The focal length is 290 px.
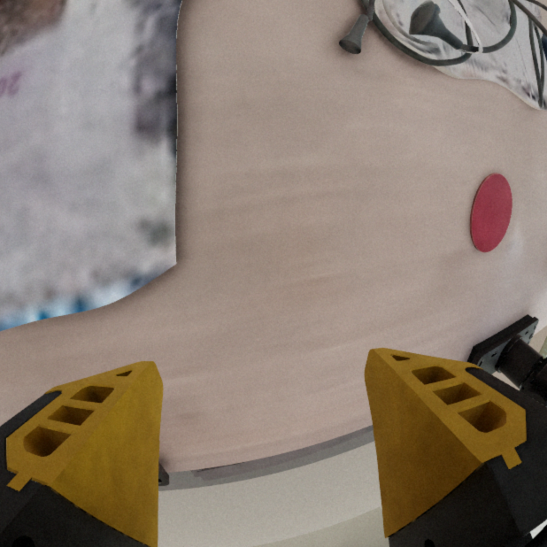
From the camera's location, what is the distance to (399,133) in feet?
0.598

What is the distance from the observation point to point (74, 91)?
108mm

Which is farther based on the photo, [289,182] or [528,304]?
[528,304]

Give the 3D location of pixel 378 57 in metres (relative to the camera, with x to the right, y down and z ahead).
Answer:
(0.078, -0.154, 0.155)

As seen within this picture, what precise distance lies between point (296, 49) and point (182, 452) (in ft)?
1.257

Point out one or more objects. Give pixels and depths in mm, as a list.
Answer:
- curved mottled sheet (96, 51): 101 mm
- red round coaster (483, 229): 241 mm

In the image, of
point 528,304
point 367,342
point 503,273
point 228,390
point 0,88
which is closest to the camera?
point 0,88

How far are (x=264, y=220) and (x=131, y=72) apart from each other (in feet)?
0.408

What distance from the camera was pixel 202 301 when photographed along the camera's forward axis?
0.642 ft

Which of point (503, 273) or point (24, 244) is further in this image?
point (503, 273)

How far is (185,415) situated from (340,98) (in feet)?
0.961

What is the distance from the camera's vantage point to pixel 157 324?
19.4 cm

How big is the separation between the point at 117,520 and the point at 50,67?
0.204m

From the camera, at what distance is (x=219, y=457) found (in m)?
0.282

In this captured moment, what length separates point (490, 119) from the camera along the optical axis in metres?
0.197

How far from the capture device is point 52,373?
18.5 cm

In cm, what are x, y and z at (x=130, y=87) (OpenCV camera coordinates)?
(-7.6, -10.3, 11.8)

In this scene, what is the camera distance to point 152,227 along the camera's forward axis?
15.4 centimetres
